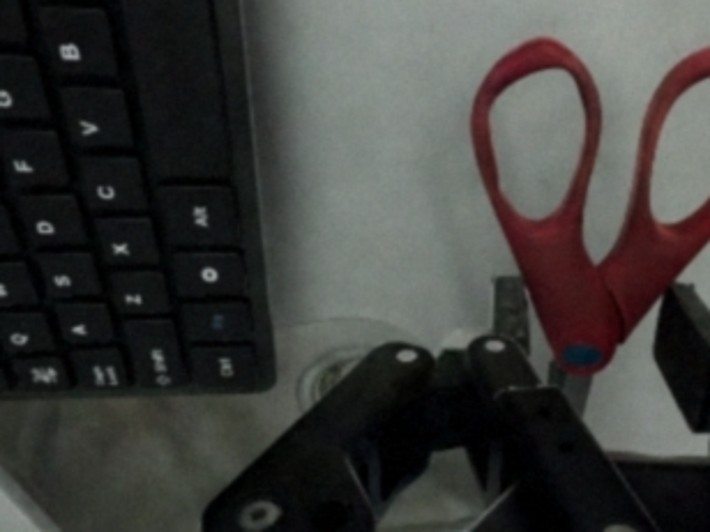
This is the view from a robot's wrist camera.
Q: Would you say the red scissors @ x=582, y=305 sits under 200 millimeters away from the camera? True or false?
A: True.
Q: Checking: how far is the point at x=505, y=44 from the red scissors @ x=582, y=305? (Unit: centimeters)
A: Roughly 9.2 centimeters.
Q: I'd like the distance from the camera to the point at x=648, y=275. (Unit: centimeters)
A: Roughly 14.9 centimeters.
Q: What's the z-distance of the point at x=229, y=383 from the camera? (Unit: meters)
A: Roughly 0.218 meters.
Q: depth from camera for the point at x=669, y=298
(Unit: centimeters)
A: Roughly 14.9 centimeters.
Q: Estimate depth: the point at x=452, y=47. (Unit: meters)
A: Roughly 0.198 meters.
